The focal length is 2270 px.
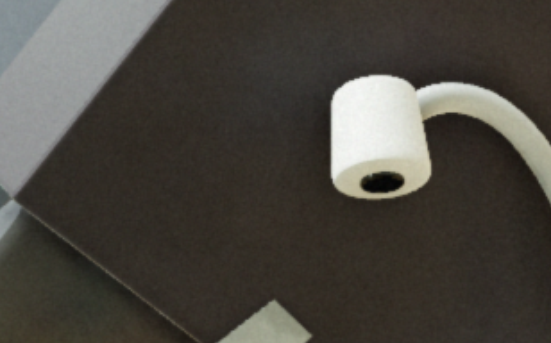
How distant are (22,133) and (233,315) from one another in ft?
0.38

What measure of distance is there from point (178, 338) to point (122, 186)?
0.14 metres

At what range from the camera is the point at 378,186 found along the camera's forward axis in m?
0.91

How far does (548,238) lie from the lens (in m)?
0.98

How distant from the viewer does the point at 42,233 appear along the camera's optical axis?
100.5 centimetres

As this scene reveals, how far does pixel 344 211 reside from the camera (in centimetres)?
95.3

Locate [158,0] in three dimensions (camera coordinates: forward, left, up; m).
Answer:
(0.922, 0.047, 0.069)

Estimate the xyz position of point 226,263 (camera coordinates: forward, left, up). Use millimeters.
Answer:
(942, 20, -38)

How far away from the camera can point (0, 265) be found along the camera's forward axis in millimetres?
1001

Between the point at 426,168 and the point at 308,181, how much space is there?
64 millimetres

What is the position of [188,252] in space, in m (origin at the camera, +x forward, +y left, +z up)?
(0.936, 0.036, -0.034)

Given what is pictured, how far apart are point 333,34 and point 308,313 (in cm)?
11.9

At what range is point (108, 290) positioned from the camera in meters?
1.02

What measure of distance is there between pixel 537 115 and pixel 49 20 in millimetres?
226

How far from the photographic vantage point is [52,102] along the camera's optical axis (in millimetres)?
946

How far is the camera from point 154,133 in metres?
0.92

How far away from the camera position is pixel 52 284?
101.0cm

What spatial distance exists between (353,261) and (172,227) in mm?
81
